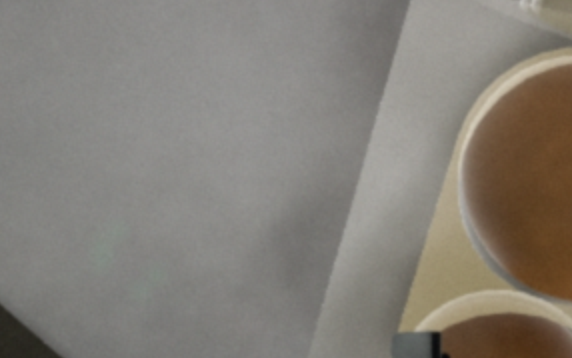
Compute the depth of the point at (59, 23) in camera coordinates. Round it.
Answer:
It's about 10 in away.
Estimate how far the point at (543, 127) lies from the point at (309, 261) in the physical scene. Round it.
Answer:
Somewhere around 3 in.
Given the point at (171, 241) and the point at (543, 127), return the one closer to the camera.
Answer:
That would be the point at (543, 127).
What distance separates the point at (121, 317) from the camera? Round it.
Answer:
It's about 11 in away.
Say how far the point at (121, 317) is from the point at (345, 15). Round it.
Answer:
Best guess: 3 in.
